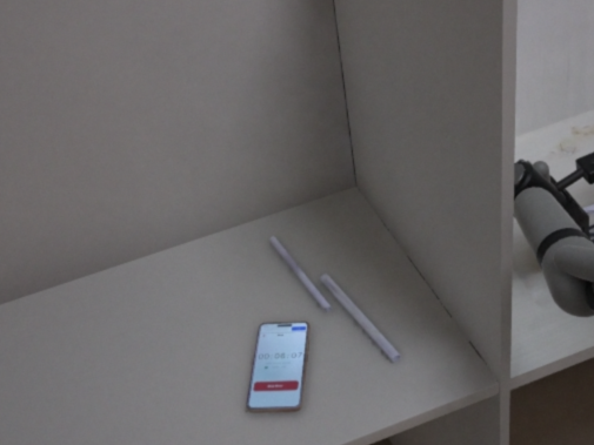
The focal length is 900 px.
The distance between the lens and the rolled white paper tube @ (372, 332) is one hundred thirty-three centimetres.
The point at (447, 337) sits one hundred thirty-two centimetres from the camera.
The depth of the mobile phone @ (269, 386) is one hundred twenty-eight centimetres.
